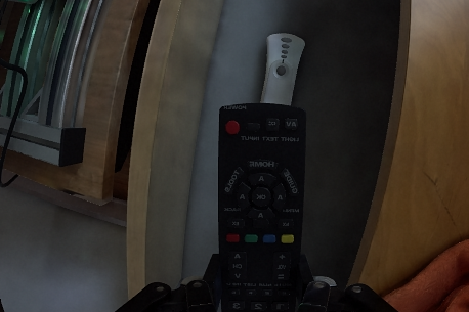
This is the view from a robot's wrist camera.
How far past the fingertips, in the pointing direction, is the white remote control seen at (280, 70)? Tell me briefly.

Looks like 24.3cm.

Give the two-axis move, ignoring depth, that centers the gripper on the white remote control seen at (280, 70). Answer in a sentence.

Shift it 2.9cm to the right and 17.6cm up.

